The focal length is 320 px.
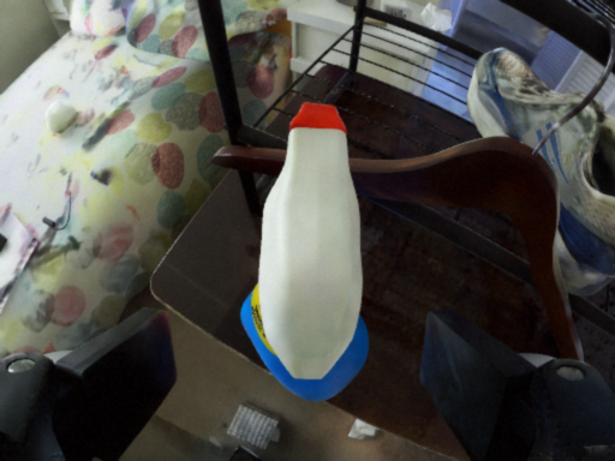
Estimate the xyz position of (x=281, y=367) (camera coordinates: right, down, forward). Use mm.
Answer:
(-16, 86, 185)

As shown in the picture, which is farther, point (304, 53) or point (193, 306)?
point (304, 53)

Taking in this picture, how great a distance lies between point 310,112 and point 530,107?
0.234 metres

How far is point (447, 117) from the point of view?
47.6cm

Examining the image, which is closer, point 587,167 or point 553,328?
point 587,167

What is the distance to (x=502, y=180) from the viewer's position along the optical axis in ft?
0.481

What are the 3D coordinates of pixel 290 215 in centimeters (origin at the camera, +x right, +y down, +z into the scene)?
(-0.5, -0.4, 9.0)

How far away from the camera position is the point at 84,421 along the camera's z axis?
0.038 meters

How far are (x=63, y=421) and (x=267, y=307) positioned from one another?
0.065 metres

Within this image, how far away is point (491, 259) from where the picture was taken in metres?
0.215

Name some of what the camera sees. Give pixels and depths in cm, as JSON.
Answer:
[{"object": "brown wooden hanger", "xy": [467, 175], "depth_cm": 15.7}, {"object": "tissue", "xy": [440, 16], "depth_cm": 76.4}, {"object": "black metal rack", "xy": [237, 130], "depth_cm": 25.7}]

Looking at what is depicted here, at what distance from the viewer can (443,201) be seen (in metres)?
0.181

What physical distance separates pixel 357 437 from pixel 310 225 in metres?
1.086

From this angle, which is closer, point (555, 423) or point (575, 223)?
point (555, 423)

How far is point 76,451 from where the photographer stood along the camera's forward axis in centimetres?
3.3

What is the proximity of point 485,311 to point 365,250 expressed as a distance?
171 millimetres

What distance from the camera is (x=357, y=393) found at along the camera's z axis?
0.303 metres

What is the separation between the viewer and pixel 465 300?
345mm
